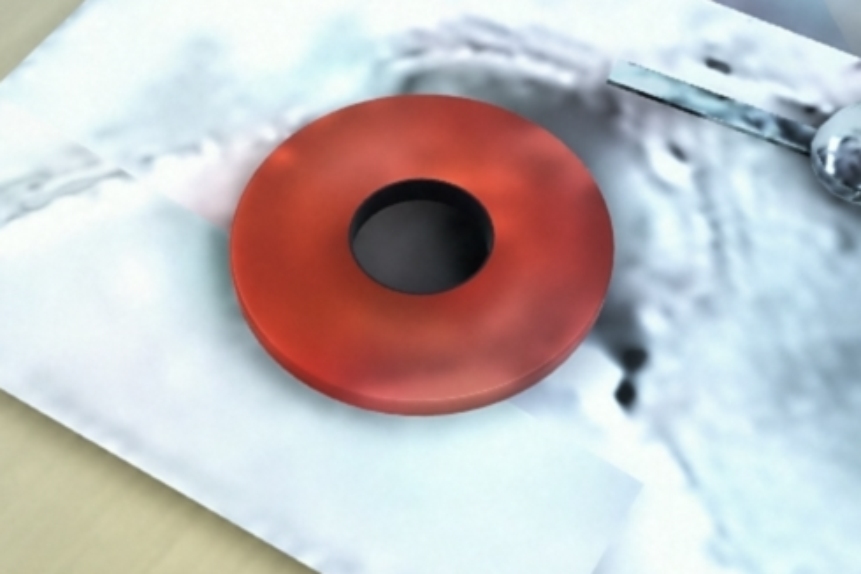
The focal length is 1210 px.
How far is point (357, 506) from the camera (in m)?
0.282
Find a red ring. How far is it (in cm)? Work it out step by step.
Pixel: (542, 213)
Edges: (230, 255), (614, 255)
Size in the image = 614 − 230 = 384 px
Actual size ≈ 9.7 cm
Depth = focal length × actual size ÷ size in the image = 1210 × 9.7 ÷ 384 = 30.6 cm
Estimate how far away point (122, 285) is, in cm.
31.2
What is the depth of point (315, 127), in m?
0.328
